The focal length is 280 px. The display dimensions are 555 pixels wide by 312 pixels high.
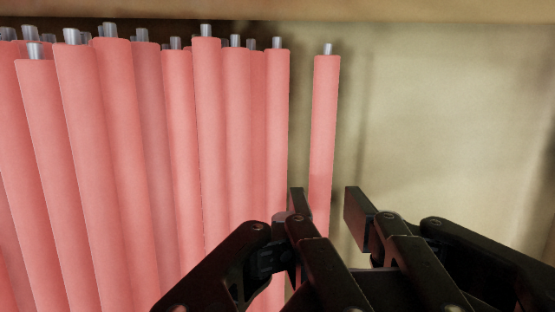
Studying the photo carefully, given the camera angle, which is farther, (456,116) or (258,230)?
(456,116)

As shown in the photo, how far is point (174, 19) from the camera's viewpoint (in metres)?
0.159

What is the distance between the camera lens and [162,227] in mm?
153

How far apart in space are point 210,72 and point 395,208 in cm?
14.9

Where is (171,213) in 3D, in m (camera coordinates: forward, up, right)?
(0.155, -0.032, -0.059)

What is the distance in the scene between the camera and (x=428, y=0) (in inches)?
4.71

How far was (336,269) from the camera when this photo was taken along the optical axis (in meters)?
0.086

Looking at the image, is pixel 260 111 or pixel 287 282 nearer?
pixel 260 111

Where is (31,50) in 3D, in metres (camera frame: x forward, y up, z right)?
(0.110, 0.041, -0.097)

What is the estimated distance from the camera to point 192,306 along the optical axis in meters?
0.078

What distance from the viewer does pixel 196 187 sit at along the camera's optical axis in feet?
0.514

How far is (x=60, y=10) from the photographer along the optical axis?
0.145 m

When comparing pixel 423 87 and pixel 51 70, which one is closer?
pixel 51 70

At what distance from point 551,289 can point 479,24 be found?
14.5 cm

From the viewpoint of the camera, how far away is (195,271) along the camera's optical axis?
0.301 ft

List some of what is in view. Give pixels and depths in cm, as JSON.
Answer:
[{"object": "pink roller", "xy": [74, 265], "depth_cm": 13.1}]

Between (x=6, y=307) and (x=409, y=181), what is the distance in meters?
0.230

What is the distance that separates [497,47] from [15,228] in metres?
0.273
